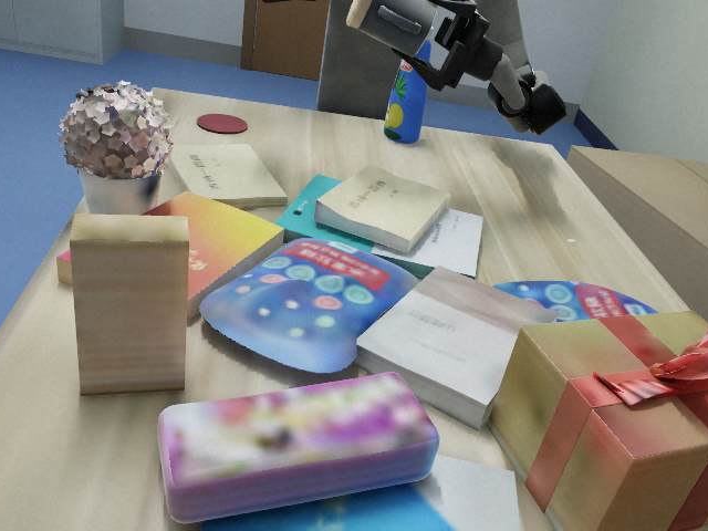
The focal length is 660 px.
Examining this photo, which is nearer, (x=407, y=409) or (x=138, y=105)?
(x=407, y=409)

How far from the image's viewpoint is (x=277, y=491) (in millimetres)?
489

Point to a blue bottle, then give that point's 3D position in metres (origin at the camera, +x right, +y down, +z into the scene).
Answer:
(403,129), at (0.095, -0.261, 1.259)

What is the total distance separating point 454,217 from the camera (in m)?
0.983

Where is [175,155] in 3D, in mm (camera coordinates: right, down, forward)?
(-274, -169, 1016)

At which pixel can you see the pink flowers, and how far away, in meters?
[114, 144], 0.755 meters

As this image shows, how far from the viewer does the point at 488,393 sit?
0.623 m

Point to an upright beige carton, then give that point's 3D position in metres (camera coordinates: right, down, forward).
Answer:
(149, 267), at (-0.165, 0.001, 0.537)

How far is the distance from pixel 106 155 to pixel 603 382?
58.6 centimetres

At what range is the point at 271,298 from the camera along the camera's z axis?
707 millimetres

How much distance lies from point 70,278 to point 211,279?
150mm

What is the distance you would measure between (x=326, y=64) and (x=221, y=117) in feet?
0.895

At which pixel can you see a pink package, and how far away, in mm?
(208, 440), 497 mm

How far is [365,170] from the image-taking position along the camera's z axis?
1.000 meters

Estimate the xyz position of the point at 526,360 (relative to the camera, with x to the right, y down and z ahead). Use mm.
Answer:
(150, 83, 567)

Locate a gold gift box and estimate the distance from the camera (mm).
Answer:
(643, 450), 459 mm

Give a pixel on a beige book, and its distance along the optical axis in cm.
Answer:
[378, 216], 88.8 cm

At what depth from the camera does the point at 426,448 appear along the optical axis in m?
0.524

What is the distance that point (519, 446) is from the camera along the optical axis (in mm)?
582

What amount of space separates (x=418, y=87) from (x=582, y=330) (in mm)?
760

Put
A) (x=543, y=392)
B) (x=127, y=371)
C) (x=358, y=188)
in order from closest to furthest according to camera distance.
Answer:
(x=543, y=392), (x=127, y=371), (x=358, y=188)

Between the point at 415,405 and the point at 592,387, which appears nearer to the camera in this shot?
the point at 592,387

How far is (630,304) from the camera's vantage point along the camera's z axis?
2.711 ft
